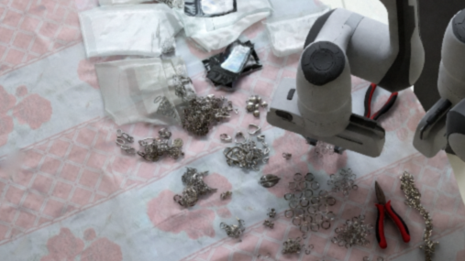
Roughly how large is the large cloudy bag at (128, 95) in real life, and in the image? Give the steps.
True size ~ 11.7 cm
Endpoints: (103, 101), (167, 87)
Size in pixels = sqrt((167 - 103)**2 + (101 - 87)**2) = 66 px
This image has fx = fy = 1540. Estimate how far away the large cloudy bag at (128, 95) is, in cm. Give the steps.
Depth = focal length * true size / size in pixels = 1540 * 11.7 / 66 = 273.0 cm
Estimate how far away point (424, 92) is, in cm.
321.5
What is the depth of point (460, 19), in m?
2.067
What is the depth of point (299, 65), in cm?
237.7
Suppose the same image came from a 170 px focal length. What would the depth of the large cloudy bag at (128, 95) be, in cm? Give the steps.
Depth = focal length * true size / size in pixels = 170 * 11.7 / 66 = 30.1 cm
